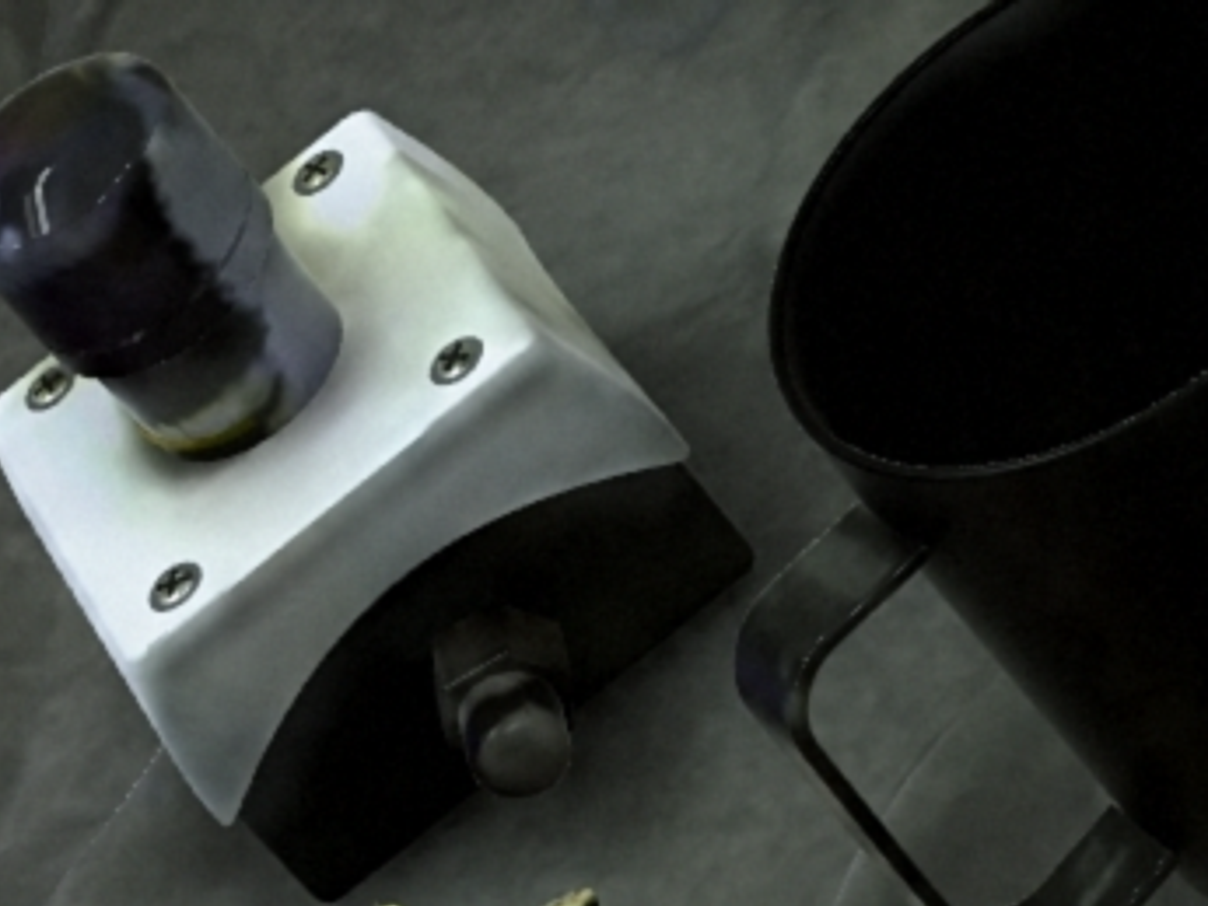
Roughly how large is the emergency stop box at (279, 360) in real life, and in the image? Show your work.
Physical size ≈ 11.3 cm
Edges: (91, 56), (547, 790)
Apparent size = √((547 − 91)² + (790 − 56)²) = 864 px
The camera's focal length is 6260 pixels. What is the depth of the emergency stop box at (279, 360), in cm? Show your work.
Depth = focal length × physical size ÷ apparent size = 6260 × 11.3 ÷ 864 = 81.9 cm
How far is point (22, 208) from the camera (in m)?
0.815
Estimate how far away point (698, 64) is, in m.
0.942
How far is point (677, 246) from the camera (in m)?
0.922
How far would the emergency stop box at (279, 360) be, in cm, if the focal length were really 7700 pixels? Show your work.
Depth = focal length × physical size ÷ apparent size = 7700 × 11.3 ÷ 864 = 100.7 cm
